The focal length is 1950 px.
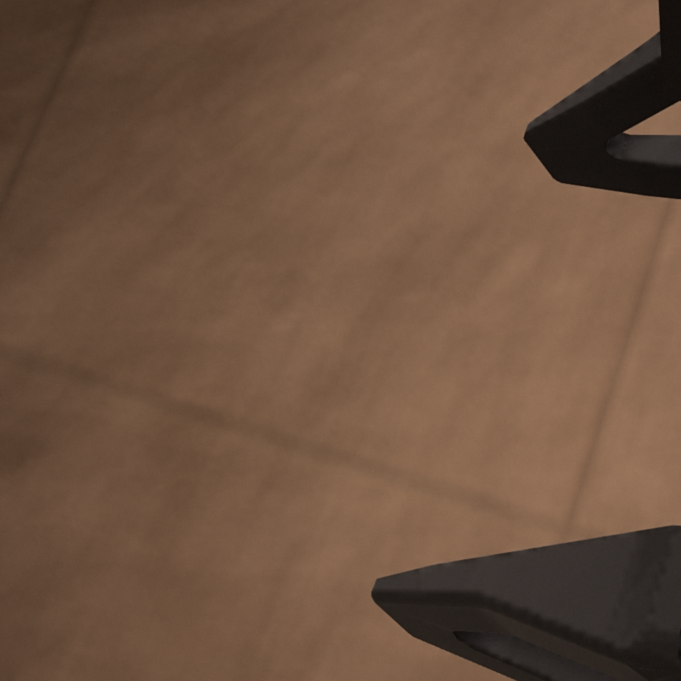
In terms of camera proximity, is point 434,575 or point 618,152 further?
point 618,152

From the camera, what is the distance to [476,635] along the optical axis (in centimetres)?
30.8

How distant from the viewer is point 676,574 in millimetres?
247

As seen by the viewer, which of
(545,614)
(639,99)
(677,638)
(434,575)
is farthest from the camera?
(639,99)

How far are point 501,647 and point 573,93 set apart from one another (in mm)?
100

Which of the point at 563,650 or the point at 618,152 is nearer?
the point at 563,650

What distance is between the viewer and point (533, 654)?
304 millimetres

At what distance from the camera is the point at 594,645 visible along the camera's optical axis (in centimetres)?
25.3

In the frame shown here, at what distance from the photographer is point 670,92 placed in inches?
8.77

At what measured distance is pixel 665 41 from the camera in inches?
8.49

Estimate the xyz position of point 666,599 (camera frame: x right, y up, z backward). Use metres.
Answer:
(0.041, -0.033, -0.246)

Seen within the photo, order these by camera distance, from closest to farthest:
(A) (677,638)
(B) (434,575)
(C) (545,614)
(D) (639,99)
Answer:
(A) (677,638)
(C) (545,614)
(B) (434,575)
(D) (639,99)

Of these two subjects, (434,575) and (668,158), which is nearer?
(434,575)

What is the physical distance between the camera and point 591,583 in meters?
0.26

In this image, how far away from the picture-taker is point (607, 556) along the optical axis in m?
0.26

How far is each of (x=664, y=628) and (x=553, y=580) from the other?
28mm

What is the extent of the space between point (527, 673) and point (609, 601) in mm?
52

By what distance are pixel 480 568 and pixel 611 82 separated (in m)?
0.09

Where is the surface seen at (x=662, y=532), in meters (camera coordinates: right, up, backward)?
(0.042, -0.025, -0.254)

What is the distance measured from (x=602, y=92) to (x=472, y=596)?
97 mm

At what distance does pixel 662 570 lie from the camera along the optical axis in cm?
24.9

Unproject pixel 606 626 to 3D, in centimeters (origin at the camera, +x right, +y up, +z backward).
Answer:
(3.5, -3.7, -25.2)
